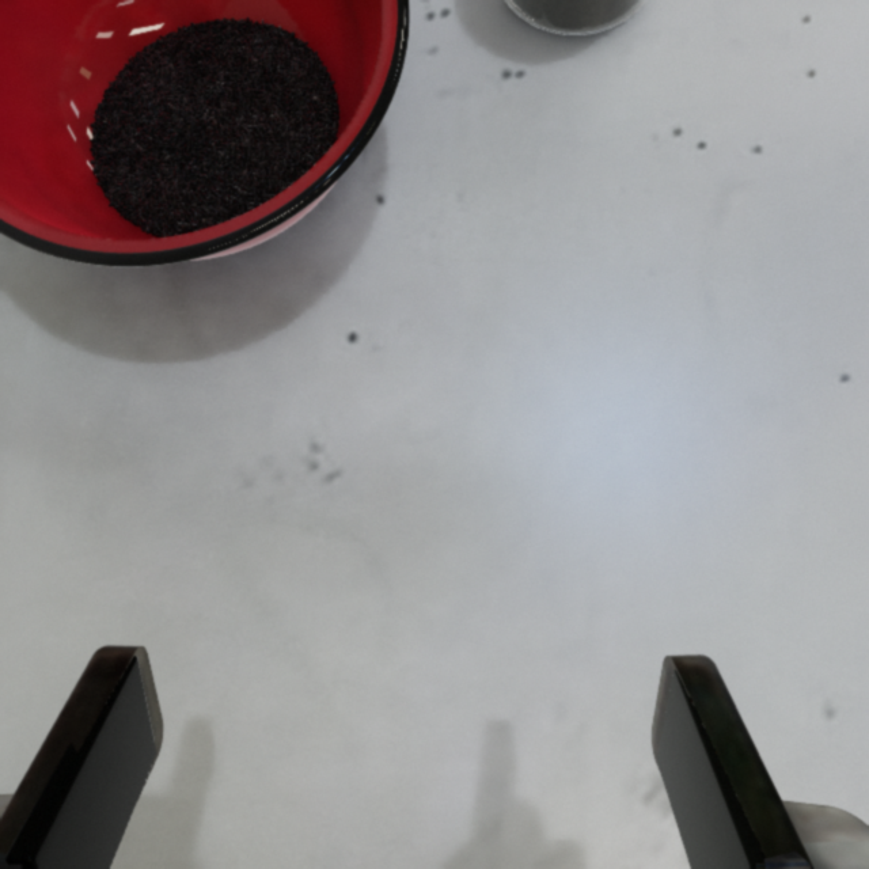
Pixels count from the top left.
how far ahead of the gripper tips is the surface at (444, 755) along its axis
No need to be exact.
approximately 0.06 meters

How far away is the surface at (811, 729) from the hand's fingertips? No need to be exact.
approximately 0.17 meters

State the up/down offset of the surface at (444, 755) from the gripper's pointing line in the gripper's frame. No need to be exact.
0.10 meters down

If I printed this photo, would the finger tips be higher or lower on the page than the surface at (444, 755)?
higher

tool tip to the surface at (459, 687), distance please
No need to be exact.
approximately 0.11 meters

